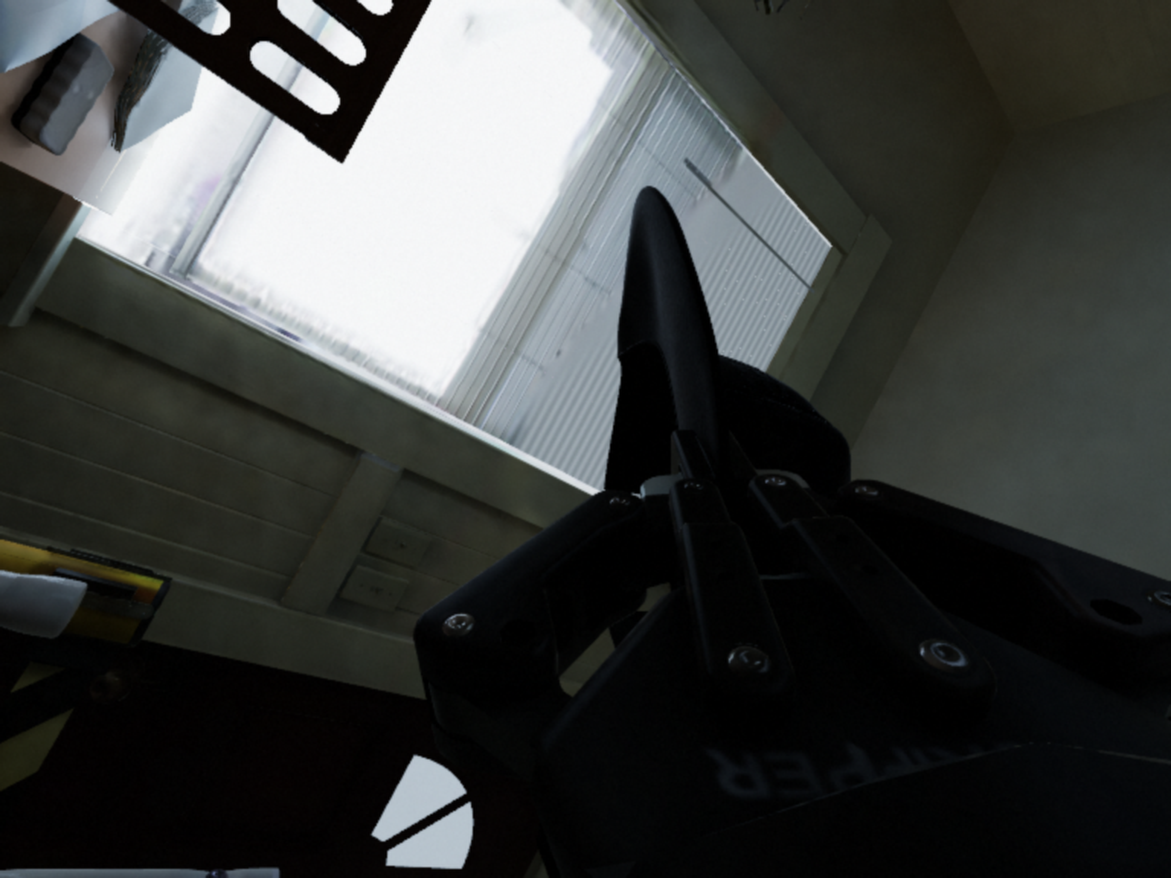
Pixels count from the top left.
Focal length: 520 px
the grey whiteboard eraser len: 10.9 centimeters
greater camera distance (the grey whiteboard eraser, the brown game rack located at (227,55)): the grey whiteboard eraser
